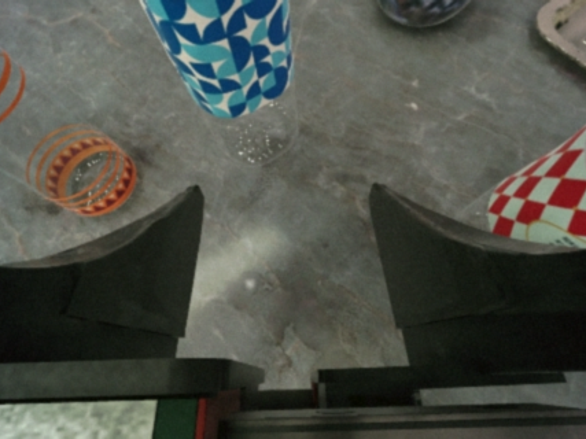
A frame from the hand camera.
Operator: Can you see whether point (465, 133) or point (367, 283) is farther from the camera?
Robot: point (465, 133)
Operator: Pick the nearer of point (441, 334) and point (479, 13).
Robot: point (441, 334)
Operator: Need depth of point (338, 65) from the camera. A rough figure will do.
Robot: roughly 28 centimeters
Operator: how far away is point (341, 74) from the camera in this shot
A rough figure will do.
Robot: roughly 28 centimeters
Operator: Find the real distance, not the image one, between point (479, 13) and point (172, 179). A rough figure will do.
Robot: roughly 33 centimeters
